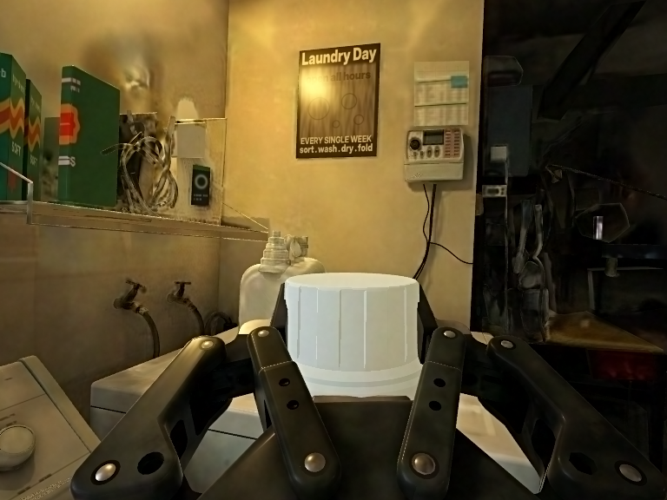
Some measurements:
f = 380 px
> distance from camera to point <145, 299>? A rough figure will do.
1.06 metres.
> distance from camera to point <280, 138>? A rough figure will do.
1.36 metres.
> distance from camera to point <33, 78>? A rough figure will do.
0.75 metres.
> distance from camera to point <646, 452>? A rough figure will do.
1.29 metres.
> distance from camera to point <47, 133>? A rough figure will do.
0.75 metres.
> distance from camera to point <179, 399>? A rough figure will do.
0.11 metres.
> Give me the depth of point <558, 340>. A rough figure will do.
1.36 metres.
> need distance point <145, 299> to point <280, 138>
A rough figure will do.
0.70 metres.
